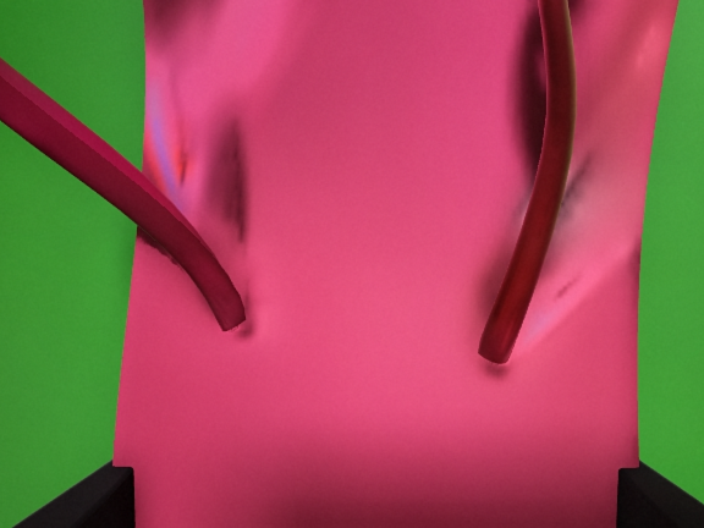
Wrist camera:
### distance from camera to the spot at (434, 477)? Use a full sentence.
In camera coordinates, the spot at (434, 477) has a depth of 9.0 cm.

### distance from camera to the spot at (612, 389)? Use a full sentence.
In camera coordinates, the spot at (612, 389) has a depth of 8.8 cm.

### distance from camera to the spot at (344, 418)? Use a full sentence.
In camera coordinates, the spot at (344, 418) has a depth of 9.0 cm.

